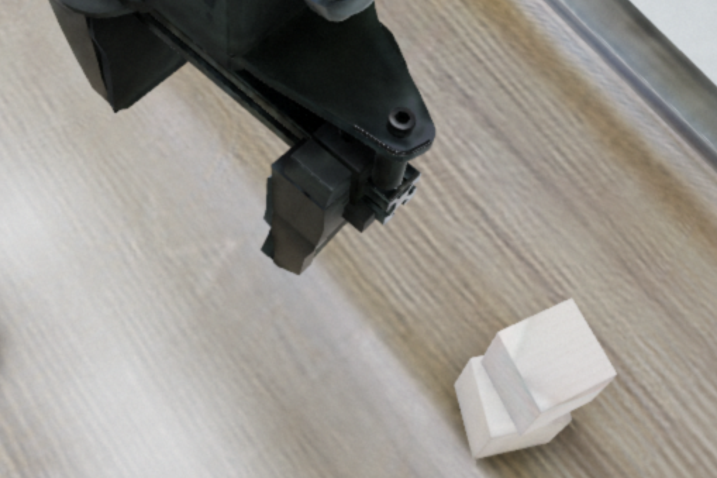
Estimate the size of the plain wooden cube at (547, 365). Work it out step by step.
Physical size ≈ 3.6 cm
Edge pixels: (523, 320), (571, 410)
Apparent size = sqrt((571 - 523)^2 + (410 - 320)^2) = 102 px
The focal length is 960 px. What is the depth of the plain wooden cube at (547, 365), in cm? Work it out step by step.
Depth = focal length * physical size / apparent size = 960 * 3.6 / 102 = 33.9 cm
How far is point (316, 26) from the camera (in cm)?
18.7
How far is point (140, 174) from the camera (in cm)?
38.8
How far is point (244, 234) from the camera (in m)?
0.38
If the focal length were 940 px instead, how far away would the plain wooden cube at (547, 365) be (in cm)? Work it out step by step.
Depth = focal length * physical size / apparent size = 940 * 3.6 / 102 = 33.2 cm
